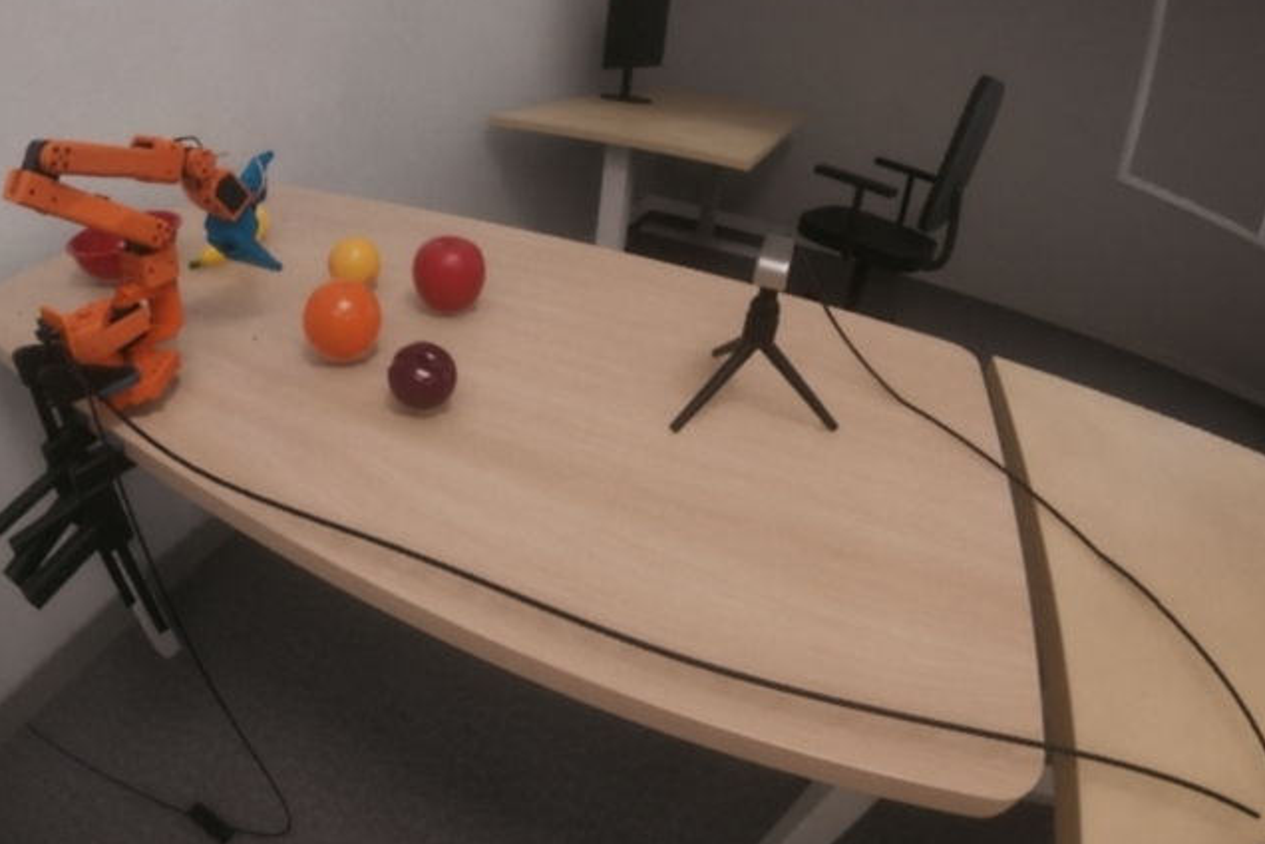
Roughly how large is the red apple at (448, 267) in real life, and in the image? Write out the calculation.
Actual size: about 7.8 cm
Opposite edges: (448, 236), (448, 312)
Apparent size = 312 - 236 = 76 px
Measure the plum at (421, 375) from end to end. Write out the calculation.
Actual size: about 5.4 cm
Opposite edges: (391, 361), (453, 391)
Apparent size = sqrt((453 - 391)^2 + (391 - 361)^2) = 69 px
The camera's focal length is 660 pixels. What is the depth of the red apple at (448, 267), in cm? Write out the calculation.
Distance = focal length * actual size / apparent size = 660 * 7.8 / 76 = 67.7 cm
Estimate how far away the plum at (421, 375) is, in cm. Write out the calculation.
Distance = focal length * actual size / apparent size = 660 * 5.4 / 69 = 51.7 cm
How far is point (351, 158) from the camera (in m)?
1.357
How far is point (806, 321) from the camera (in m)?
0.743
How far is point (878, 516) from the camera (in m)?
0.458
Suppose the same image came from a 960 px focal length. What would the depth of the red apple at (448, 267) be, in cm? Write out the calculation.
Distance = focal length * actual size / apparent size = 960 * 7.8 / 76 = 98.5 cm
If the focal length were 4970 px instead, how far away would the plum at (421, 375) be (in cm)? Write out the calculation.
Distance = focal length * actual size / apparent size = 4970 * 5.4 / 69 = 389.0 cm
